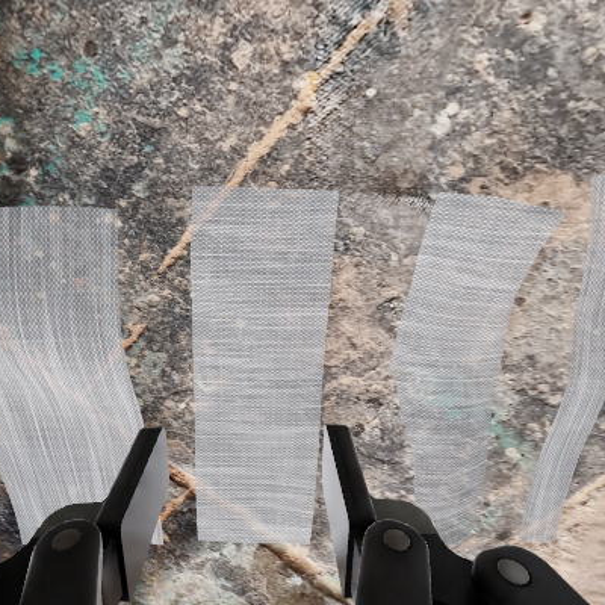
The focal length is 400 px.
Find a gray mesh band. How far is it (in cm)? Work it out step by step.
Pixel: (277, 348)
Endpoints: (193, 362), (323, 368)
Size in pixels = sqrt((323 - 193)**2 + (368 - 362)**2) = 130 px
True size ~ 9.9 cm
Depth = focal length * true size / size in pixels = 400 * 9.9 / 130 = 30.5 cm
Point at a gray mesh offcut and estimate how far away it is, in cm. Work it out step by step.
Pixel: (451, 324)
Endpoints: (414, 498), (502, 198)
Size in pixels = sqrt((502 - 414)**2 + (498 - 198)**2) = 313 px
True size ~ 23.0 cm
Depth = focal length * true size / size in pixels = 400 * 23.0 / 313 = 29.4 cm
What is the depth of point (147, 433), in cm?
11.4
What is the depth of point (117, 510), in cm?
8.7
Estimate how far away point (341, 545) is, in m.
0.092
